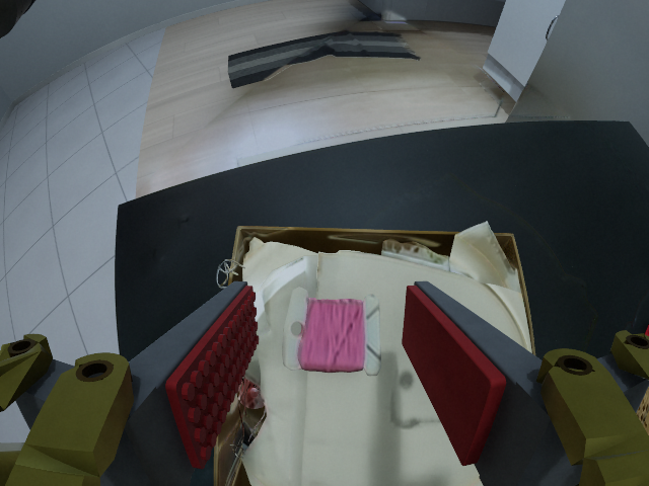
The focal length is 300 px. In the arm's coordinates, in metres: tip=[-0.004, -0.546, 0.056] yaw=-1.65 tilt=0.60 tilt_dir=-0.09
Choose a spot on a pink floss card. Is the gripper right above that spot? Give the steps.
Pink floss card: pixel (350, 336)
Spot straight below the gripper: (329, 330)
Gap right in the image: about 0.008 m
Gap up in the image: about -0.002 m
Image right, in the arm's axes = (cos(yaw), sin(yaw)) = (cos(-1.65), sin(-1.65)) = (-0.079, -0.997)
Image up, in the arm's axes = (-sin(yaw), cos(yaw)) = (0.997, -0.079)
Move = gap right * image right + gap up * image up = 0.008 * (-0.079, -0.997) + (-0.002) * (0.997, -0.079) = (-0.003, -0.008) m
Goal = tip + move = (-0.004, -0.546) + (-0.003, -0.008) = (-0.007, -0.554) m
Distance to move = sqrt((-0.003)^2 + (-0.008)^2) = 0.009 m
Lined up (within 0.02 m)? 0.009 < 0.02, so yes
